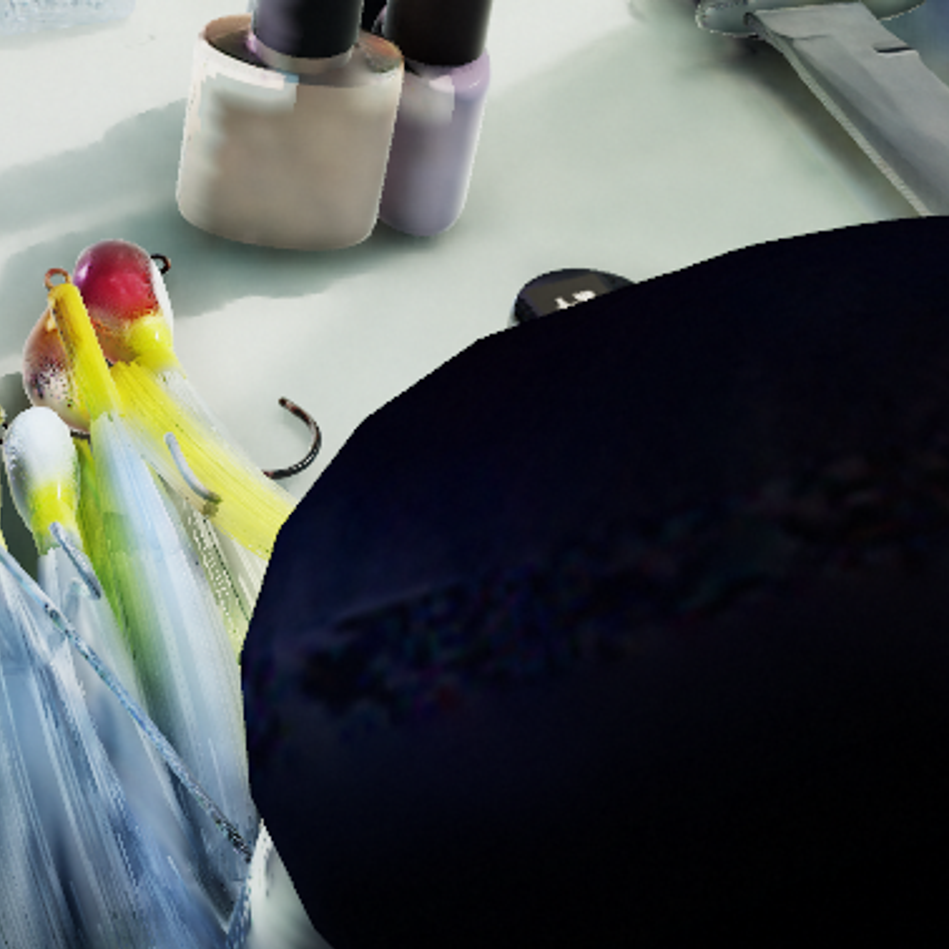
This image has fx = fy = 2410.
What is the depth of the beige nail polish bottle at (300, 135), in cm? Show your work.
Physical size ≈ 3.4 cm
Opposite edges: (185, 120), (388, 147)
Size in pixels = √((388 - 185)² + (147 - 120)²) = 205 px
Depth = focal length × physical size / size in pixels = 2410 × 3.4 / 205 = 40.0 cm
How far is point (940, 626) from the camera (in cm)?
16.8
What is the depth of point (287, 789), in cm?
17.2
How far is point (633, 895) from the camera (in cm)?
17.0
